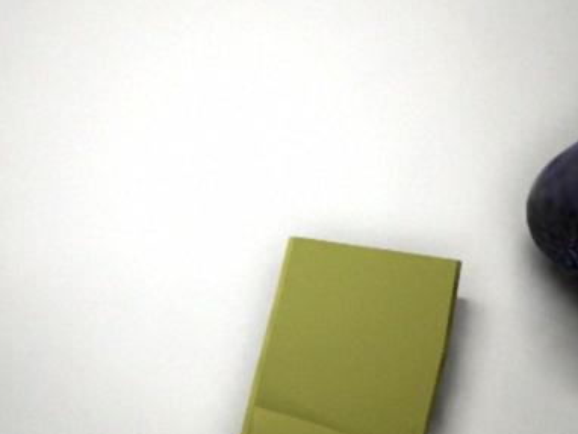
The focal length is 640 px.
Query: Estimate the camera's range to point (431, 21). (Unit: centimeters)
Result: 13.4 cm.
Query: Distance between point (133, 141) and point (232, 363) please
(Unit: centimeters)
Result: 4.9 cm.
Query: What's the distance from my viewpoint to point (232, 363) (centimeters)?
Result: 12.0 cm.
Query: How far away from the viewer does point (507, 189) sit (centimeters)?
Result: 12.5 cm.
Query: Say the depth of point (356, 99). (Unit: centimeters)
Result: 13.1 cm.
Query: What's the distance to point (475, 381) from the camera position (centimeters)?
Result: 11.7 cm.
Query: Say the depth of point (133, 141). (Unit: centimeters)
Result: 13.2 cm.
